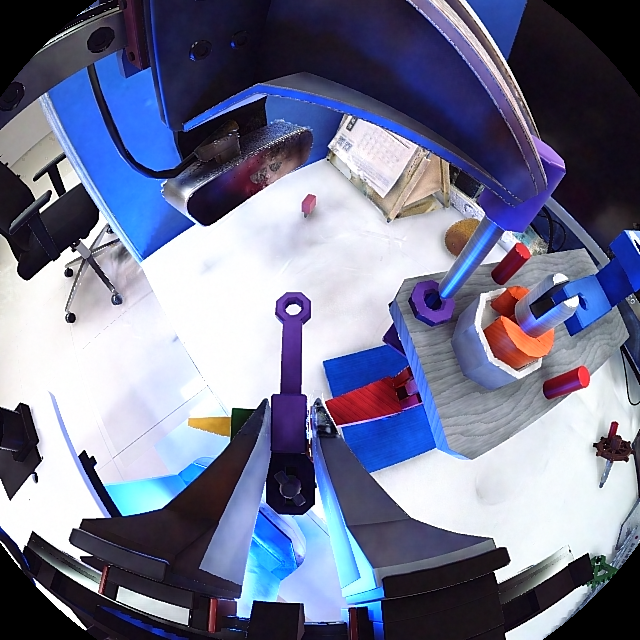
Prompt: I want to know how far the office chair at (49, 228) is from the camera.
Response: ~73.8 cm

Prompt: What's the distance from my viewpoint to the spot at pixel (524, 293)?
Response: ~7.4 cm

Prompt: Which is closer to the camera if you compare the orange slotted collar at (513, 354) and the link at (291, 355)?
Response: the orange slotted collar

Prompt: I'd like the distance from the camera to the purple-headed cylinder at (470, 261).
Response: ~6.8 cm

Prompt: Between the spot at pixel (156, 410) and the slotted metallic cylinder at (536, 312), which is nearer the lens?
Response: the slotted metallic cylinder at (536, 312)

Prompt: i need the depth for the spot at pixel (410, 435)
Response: ~24.4 cm

